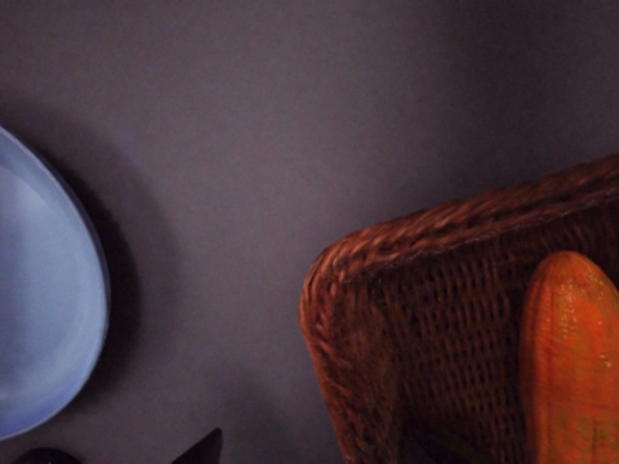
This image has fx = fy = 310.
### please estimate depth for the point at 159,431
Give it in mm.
209 millimetres.

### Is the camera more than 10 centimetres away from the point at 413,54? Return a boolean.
True

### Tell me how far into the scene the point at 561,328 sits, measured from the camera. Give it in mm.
151 millimetres.

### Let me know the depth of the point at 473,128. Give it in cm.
17.6 centimetres.

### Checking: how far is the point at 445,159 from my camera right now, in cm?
17.9 centimetres.

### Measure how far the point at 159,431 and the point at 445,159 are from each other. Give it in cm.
25.2 centimetres.

